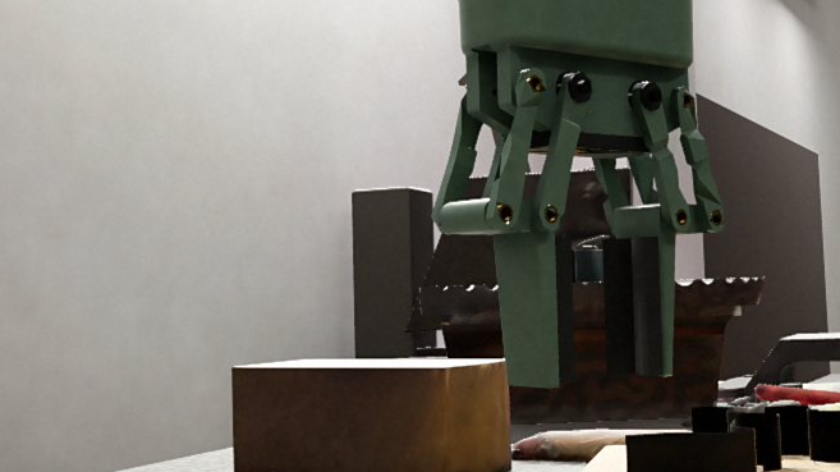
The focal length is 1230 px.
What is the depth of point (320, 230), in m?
1.16
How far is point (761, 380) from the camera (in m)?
1.29
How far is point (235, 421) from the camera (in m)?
0.74
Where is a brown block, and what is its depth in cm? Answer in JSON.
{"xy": [390, 416], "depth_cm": 68.4}
